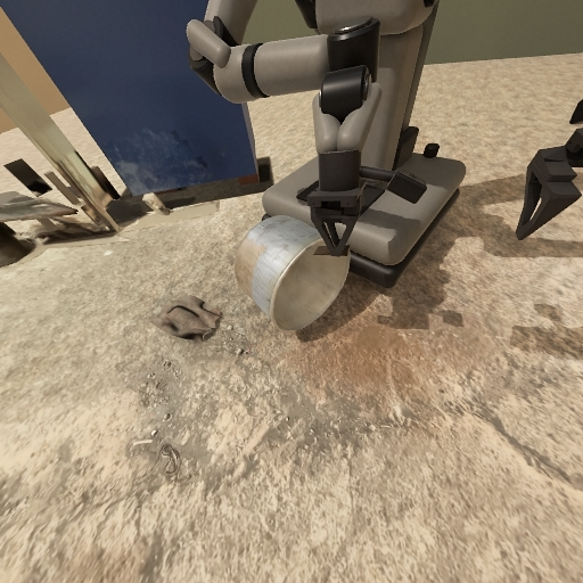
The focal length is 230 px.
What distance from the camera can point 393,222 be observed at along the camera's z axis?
1.788 feet

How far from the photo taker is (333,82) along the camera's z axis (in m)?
0.268

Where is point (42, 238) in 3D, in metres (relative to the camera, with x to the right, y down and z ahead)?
(-1.080, -0.230, 0.989)

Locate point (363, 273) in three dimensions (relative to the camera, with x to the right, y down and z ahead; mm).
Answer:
(195, -48, 615)

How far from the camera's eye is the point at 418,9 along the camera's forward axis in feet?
1.198

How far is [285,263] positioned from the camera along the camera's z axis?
0.441 metres

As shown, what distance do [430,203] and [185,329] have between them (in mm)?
731

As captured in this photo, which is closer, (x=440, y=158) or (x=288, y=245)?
(x=288, y=245)

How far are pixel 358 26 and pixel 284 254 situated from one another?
1.021 feet

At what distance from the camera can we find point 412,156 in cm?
73.0

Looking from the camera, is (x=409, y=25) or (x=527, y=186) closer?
(x=527, y=186)

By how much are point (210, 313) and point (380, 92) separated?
23.76 inches

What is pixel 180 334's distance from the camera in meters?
0.629

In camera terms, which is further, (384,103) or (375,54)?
(384,103)

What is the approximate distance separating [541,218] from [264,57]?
1.339 feet

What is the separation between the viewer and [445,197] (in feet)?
2.039

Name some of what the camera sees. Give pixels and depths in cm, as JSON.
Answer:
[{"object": "grey brown rag", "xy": [187, 317], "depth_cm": 64.5}, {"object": "metal cylinder", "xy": [278, 260], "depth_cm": 45.3}]

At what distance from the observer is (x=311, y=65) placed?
1.001 ft
